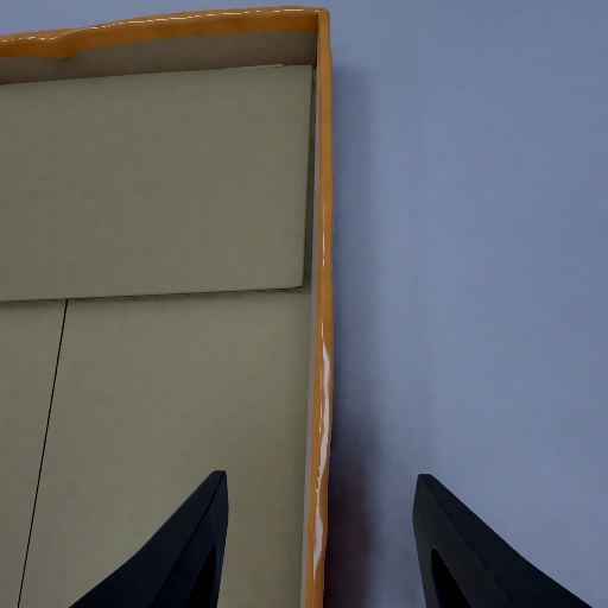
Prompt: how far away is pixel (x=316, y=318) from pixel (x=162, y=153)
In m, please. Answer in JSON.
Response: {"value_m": 0.118}

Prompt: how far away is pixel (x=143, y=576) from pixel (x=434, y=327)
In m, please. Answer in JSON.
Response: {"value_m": 0.149}

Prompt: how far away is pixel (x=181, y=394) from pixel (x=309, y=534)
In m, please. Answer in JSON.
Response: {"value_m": 0.083}

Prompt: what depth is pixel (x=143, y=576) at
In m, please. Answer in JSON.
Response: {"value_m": 0.061}

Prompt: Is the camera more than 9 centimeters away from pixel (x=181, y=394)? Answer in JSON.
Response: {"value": true}

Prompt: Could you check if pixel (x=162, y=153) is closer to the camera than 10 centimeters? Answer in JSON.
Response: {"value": false}

